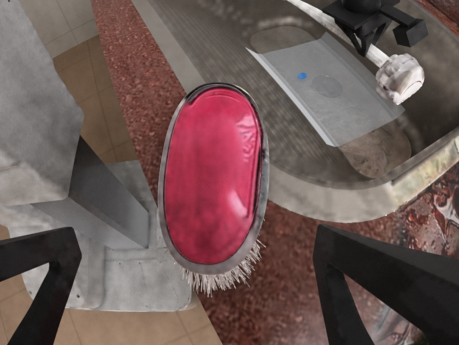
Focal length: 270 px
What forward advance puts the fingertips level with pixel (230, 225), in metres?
0.049 metres

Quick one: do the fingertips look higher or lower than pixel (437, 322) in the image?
higher

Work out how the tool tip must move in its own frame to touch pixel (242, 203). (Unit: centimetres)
right 2.1 centimetres, down 1.2 centimetres and forward 5.9 centimetres

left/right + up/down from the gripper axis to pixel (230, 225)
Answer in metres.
right 0.014 metres and down 0.021 metres

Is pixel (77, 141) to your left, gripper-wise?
yep

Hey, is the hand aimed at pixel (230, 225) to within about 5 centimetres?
yep

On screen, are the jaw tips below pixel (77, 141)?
yep

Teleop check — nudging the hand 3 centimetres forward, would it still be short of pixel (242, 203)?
yep

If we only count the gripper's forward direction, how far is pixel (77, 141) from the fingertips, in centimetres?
30.7 centimetres

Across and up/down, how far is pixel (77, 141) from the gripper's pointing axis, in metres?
left 0.240 metres and down 0.021 metres

